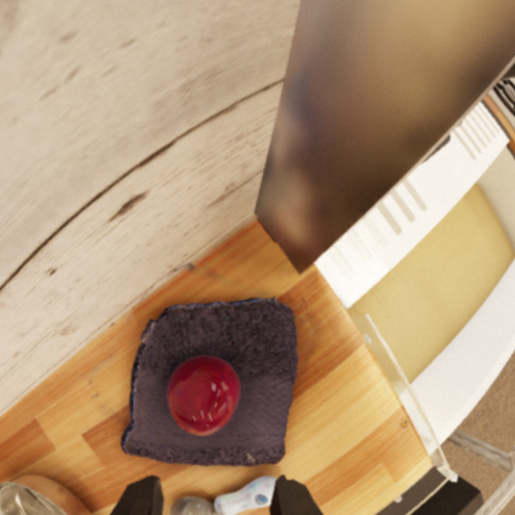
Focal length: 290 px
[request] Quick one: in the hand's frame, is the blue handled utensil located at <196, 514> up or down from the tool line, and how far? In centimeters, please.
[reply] Down: 7.3 cm.
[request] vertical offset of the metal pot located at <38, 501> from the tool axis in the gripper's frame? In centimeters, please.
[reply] Down: 11.1 cm.
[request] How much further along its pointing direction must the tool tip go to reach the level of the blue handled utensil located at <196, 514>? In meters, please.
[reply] 0.033 m.
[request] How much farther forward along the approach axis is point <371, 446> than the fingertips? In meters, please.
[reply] 0.056 m.
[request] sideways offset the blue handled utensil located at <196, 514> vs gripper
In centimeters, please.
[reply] Left: 1.3 cm.
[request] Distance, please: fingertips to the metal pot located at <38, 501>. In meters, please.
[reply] 0.195 m.
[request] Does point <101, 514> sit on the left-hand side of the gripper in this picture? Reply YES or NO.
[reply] YES.
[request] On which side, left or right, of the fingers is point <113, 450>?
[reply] Left.
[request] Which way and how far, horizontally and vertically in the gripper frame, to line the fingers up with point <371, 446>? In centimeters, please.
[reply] Right: 11.1 cm / down: 4.1 cm.
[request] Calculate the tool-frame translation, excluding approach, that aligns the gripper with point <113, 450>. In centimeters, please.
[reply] Left: 7.2 cm / down: 4.4 cm.
